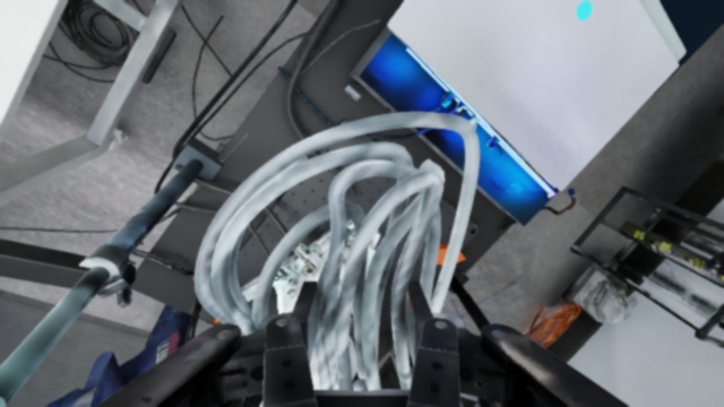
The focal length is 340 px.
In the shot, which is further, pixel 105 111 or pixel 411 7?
pixel 105 111

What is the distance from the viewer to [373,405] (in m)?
0.086

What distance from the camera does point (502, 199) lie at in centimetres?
62.1

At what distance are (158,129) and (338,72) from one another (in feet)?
3.134

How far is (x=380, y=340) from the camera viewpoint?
823 mm

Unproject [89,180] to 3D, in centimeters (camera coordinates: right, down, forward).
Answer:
(-99.4, -8.5, 125.5)

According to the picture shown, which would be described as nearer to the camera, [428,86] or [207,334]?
[207,334]

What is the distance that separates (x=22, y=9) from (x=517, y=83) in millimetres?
679

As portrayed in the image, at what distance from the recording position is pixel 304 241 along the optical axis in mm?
669

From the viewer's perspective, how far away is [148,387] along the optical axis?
8.9 cm

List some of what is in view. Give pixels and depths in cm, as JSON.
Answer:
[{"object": "coiled grey cable", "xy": [249, 199], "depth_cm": 13.4}]

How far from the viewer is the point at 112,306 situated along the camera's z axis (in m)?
1.463

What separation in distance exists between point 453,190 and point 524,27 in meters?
0.320

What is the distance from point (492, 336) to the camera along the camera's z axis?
0.111 metres

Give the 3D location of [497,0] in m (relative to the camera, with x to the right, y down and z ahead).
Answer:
(0.175, -0.263, 0.445)

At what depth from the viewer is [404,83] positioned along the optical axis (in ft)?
1.668

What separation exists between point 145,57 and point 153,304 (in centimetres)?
104.2

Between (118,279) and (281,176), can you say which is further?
(118,279)
